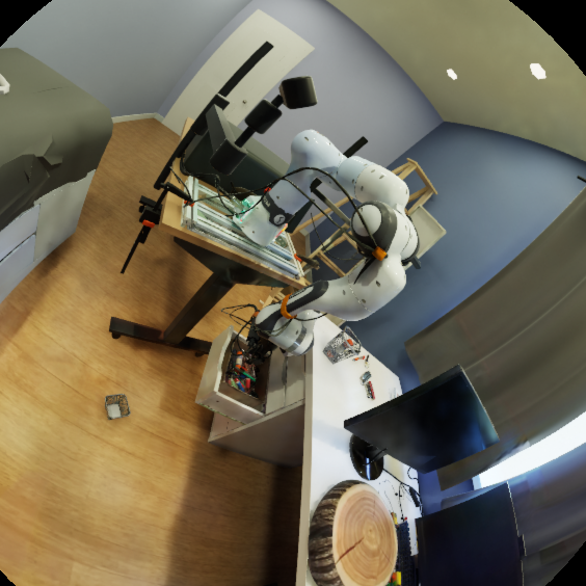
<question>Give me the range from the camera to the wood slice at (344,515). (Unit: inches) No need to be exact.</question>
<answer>18</answer>
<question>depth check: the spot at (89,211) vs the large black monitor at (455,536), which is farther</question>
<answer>spot at (89,211)</answer>
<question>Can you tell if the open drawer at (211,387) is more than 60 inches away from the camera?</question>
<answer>no</answer>
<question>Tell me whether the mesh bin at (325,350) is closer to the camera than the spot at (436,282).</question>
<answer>yes</answer>
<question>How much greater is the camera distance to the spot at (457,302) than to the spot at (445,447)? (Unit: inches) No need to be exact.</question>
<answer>29</answer>
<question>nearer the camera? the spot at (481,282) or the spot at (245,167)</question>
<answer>spot at (245,167)</answer>
